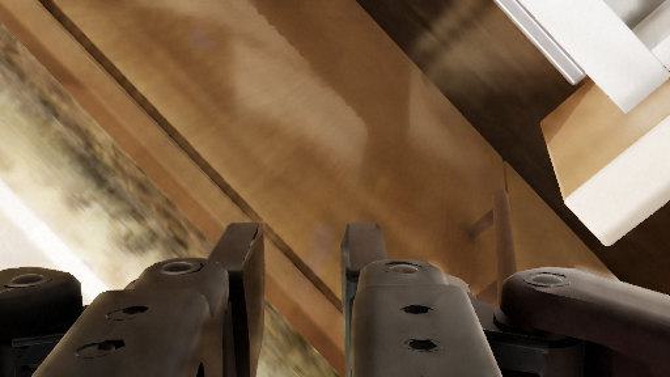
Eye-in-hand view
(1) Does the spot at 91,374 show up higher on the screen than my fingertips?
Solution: no
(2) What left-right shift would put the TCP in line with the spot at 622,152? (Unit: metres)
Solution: 0.080 m right
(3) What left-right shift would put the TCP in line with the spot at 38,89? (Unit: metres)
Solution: 0.073 m left
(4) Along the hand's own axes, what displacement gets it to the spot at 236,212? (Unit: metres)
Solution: 0.033 m left / 0.015 m down / 0.142 m forward
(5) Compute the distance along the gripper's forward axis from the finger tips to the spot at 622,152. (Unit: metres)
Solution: 0.049 m
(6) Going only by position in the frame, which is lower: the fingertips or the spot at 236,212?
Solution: the fingertips
